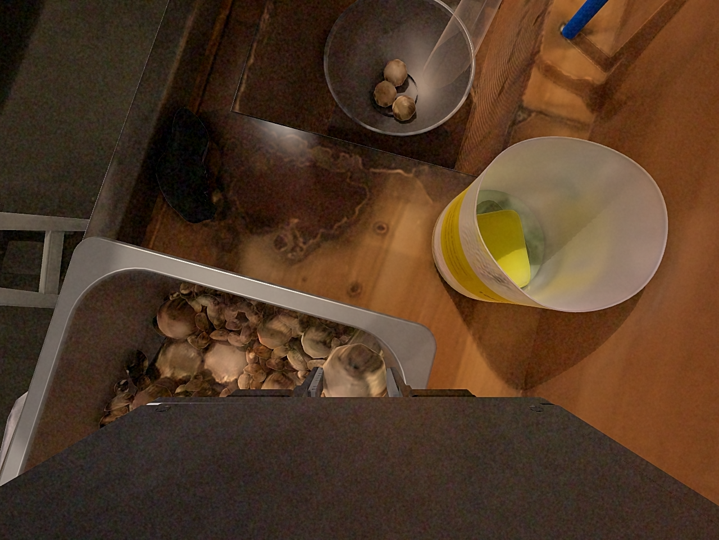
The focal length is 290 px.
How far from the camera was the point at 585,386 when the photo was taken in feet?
0.96

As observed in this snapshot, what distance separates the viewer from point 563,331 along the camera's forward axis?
345 mm

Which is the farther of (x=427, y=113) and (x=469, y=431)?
(x=427, y=113)

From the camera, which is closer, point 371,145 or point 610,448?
point 610,448

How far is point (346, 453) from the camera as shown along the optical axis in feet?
0.24

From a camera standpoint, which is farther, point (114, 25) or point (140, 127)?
point (114, 25)

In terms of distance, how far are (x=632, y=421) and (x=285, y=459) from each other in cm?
30.4

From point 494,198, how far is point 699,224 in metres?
0.19

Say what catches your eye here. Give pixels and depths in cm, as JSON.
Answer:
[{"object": "grey stool", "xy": [32, 298], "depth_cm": 103.5}, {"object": "blue pipe", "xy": [577, 20], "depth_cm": 39.3}, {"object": "translucent plastic container", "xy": [600, 254], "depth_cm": 29.1}]

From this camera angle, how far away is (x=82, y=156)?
4.076ft

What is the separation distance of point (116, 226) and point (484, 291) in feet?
1.42

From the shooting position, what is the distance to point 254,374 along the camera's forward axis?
33.0cm

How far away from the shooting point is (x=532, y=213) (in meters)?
0.39

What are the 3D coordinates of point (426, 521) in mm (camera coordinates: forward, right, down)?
(53, 12, 45)

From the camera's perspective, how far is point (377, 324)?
0.25 meters

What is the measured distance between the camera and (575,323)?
12.98 inches

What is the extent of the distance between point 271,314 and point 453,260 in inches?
8.36

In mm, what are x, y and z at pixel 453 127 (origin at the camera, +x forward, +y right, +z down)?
(639, 204, -308)
